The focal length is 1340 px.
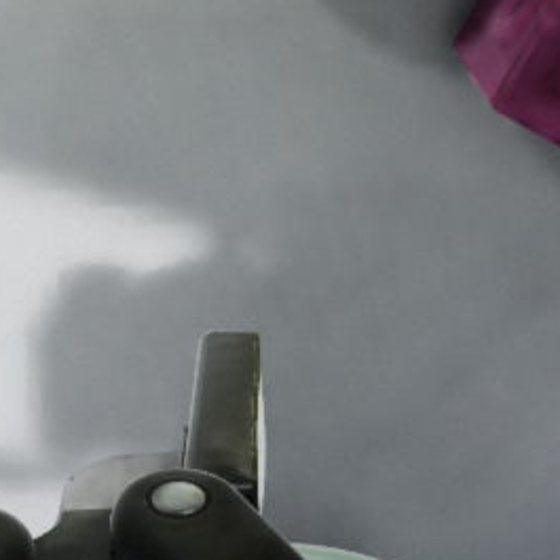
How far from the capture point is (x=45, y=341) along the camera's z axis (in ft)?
0.99

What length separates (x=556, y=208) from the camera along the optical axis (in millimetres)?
295

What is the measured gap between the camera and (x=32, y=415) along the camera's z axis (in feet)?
1.02

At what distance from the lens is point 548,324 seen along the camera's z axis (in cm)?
30.5

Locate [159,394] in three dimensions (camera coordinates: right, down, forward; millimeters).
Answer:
(-28, 26, 309)

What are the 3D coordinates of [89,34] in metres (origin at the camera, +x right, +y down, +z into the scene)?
(-0.040, -0.051, 0.280)

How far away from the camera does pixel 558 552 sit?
32.6cm

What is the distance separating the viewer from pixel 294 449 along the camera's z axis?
0.31 meters

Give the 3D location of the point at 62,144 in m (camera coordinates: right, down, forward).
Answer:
(-0.047, -0.029, 0.288)

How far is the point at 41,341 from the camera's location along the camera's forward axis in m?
0.30

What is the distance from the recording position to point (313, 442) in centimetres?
31.4

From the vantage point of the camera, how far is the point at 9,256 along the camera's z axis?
0.30m
